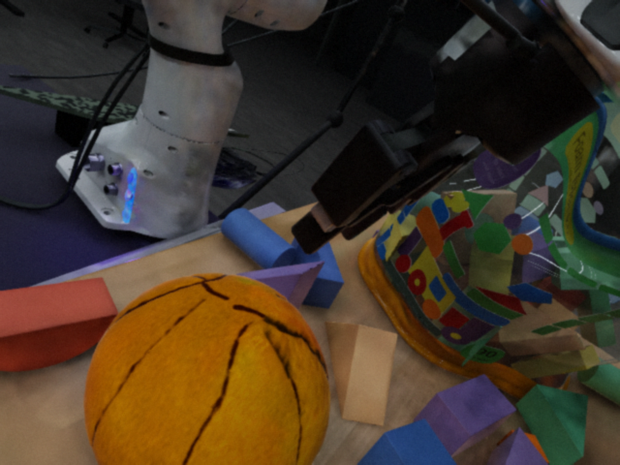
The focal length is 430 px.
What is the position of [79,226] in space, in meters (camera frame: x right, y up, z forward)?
(-0.297, 0.008, 0.556)

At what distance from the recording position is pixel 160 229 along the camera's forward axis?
1.857 feet

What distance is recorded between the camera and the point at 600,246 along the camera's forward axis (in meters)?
0.315

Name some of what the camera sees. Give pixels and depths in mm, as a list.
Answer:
- camouflage board (86, 107): 687 mm
- blue cylinder (268, 253): 427 mm
- tan triangle block (353, 360): 344 mm

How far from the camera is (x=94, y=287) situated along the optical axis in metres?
0.291

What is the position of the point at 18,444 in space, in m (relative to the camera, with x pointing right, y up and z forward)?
(-0.158, -0.115, 0.234)

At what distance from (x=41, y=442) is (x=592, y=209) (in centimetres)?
62.8

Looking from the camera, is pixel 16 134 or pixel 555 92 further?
pixel 16 134

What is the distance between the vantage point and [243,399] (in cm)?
19.7

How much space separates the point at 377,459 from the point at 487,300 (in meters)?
0.179

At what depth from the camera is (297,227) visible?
276mm

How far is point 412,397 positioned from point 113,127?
1.605 ft

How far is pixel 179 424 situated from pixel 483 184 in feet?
1.151

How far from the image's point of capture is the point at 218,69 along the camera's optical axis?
473mm

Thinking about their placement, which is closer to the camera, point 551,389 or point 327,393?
point 327,393

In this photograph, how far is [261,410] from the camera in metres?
0.199

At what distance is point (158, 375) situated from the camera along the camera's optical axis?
0.196 m

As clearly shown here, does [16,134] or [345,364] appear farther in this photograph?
[16,134]
